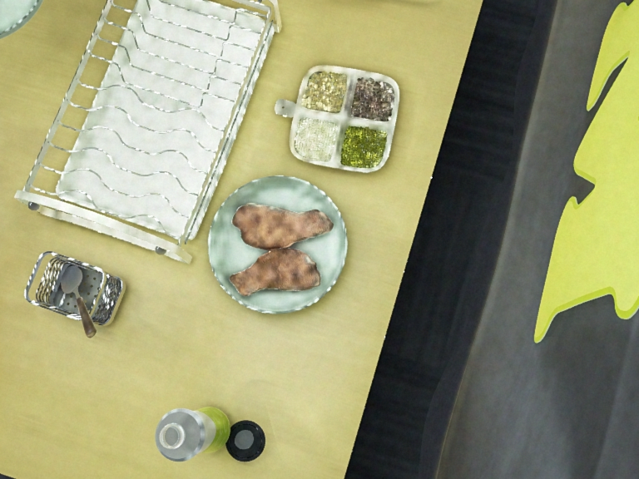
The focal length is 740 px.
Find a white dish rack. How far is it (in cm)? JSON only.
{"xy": [158, 242], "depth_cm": 102.6}
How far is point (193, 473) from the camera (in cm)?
106.8
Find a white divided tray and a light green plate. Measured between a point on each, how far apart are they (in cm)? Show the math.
White divided tray: pixel (329, 112), depth: about 115.6 cm
Light green plate: pixel (220, 244), depth: about 112.2 cm
Gap across the image: about 26.7 cm
Depth gap = 115.6 - 112.2 = 3.4 cm
Distance = sqrt(gap across the image^2 + depth gap^2) = sqrt(26.7^2 + 3.4^2) = 26.9 cm
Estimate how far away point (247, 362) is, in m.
1.096
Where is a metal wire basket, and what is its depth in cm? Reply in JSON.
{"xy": [106, 303], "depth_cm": 107.1}
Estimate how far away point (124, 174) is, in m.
1.154
